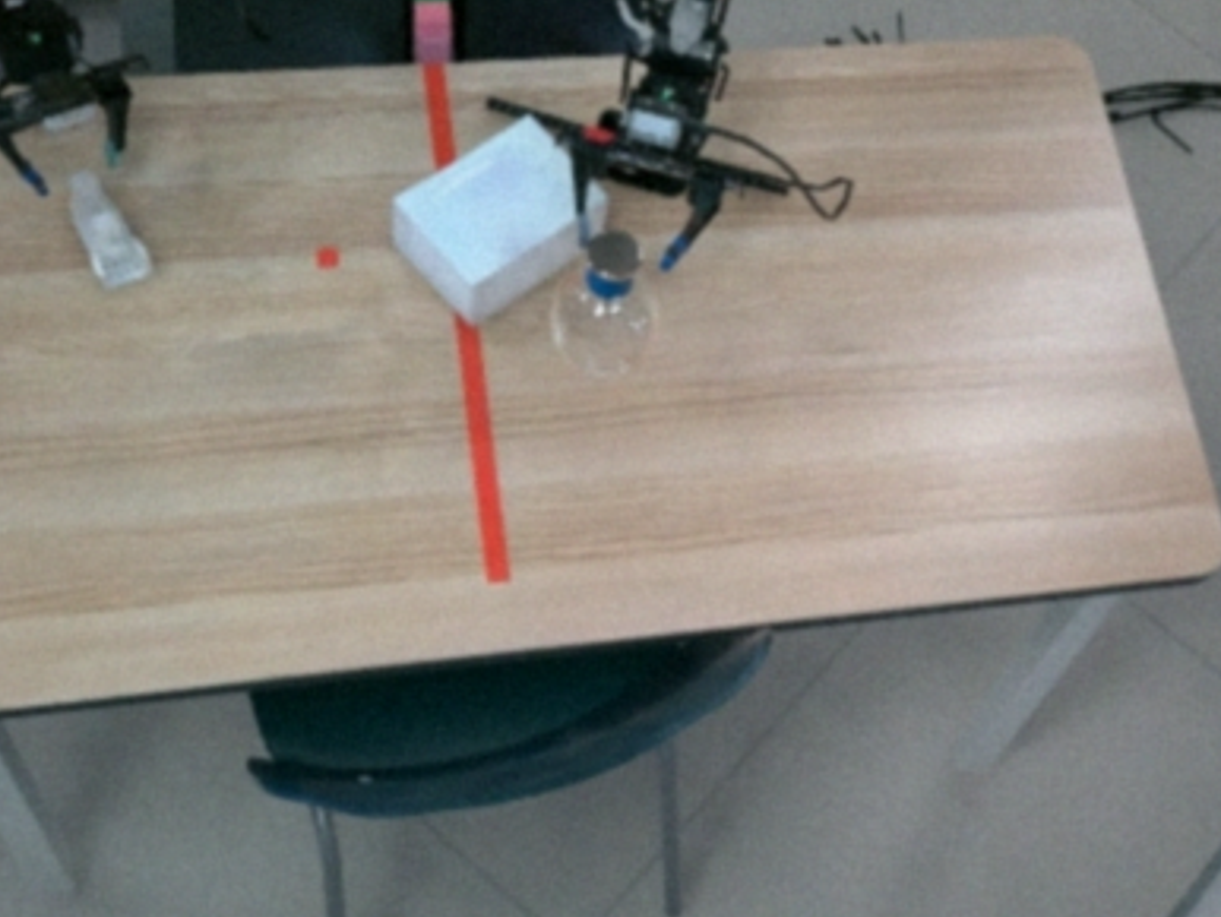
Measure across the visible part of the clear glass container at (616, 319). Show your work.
Physical size: about 9.3 cm
Opposite edges: (551, 319), (657, 319)
Size in pixels = 657 - 551 = 106 px
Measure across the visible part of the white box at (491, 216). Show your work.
Physical size: about 13.1 cm
Opposite edges: (455, 161), (537, 284)
Size in pixels = sqrt((537 - 455)^2 + (284 - 161)^2) = 148 px
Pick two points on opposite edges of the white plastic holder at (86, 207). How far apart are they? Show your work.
Physical size: about 10.1 cm
Opposite edges: (76, 174), (130, 280)
Size in pixels = sqrt((130 - 76)^2 + (280 - 174)^2) = 119 px
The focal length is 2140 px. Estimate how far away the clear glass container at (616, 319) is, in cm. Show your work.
Distance from the camera = focal length * physical size / size in pixels = 2140 * 9.3 / 106 = 187.8 cm
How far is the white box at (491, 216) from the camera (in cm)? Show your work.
Distance from the camera = focal length * physical size / size in pixels = 2140 * 13.1 / 148 = 189.4 cm
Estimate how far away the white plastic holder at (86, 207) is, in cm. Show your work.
Distance from the camera = focal length * physical size / size in pixels = 2140 * 10.1 / 119 = 181.6 cm
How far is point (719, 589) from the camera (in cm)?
185.8
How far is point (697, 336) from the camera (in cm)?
196.0
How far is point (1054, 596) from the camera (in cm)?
192.8
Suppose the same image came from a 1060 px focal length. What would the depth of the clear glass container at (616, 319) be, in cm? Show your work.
Distance from the camera = focal length * physical size / size in pixels = 1060 * 9.3 / 106 = 93.0 cm
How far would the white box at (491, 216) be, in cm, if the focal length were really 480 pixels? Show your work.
Distance from the camera = focal length * physical size / size in pixels = 480 * 13.1 / 148 = 42.5 cm
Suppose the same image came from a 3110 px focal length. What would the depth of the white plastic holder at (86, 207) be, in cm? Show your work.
Distance from the camera = focal length * physical size / size in pixels = 3110 * 10.1 / 119 = 264.0 cm
